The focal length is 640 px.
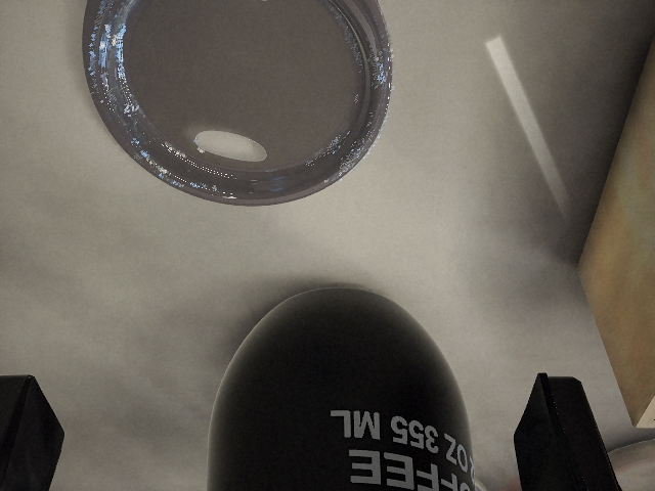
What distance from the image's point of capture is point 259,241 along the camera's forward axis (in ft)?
0.723

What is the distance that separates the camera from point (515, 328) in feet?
0.832

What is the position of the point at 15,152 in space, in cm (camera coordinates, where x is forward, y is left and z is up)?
(19.4, 9.4, 2.8)

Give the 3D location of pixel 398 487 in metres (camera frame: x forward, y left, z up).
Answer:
(0.169, -0.019, -0.064)

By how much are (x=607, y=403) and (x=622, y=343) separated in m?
0.117

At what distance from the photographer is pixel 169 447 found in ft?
1.049

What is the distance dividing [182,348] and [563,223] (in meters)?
0.154

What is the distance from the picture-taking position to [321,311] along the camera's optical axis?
211 millimetres

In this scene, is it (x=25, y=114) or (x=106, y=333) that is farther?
(x=106, y=333)

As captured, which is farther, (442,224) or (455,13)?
(442,224)

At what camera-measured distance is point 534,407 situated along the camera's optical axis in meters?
0.110

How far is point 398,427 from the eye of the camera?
7.12 inches

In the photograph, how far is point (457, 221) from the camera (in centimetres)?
21.4

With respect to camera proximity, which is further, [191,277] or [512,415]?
[512,415]

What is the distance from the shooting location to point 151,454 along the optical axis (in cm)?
32.5

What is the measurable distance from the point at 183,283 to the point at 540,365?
0.497 feet

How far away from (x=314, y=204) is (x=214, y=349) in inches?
3.50

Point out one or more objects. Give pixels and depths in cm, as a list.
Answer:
- clear lid (272,70): 16.6 cm
